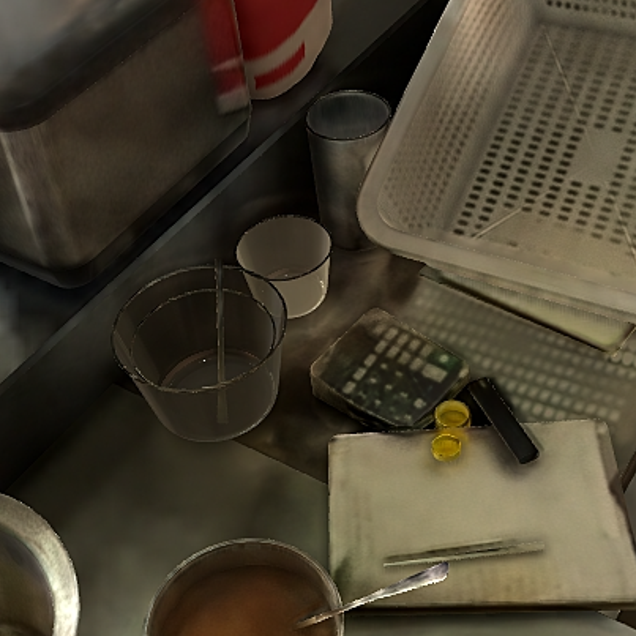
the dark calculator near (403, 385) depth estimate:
1103 mm
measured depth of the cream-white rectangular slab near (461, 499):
1004 mm
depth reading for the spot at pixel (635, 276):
1177 mm
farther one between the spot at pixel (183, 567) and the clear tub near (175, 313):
the clear tub near (175, 313)
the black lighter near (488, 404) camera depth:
1066 mm
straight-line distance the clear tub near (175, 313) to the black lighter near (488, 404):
338 mm
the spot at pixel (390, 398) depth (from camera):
1093 mm
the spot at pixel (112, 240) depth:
1087 mm
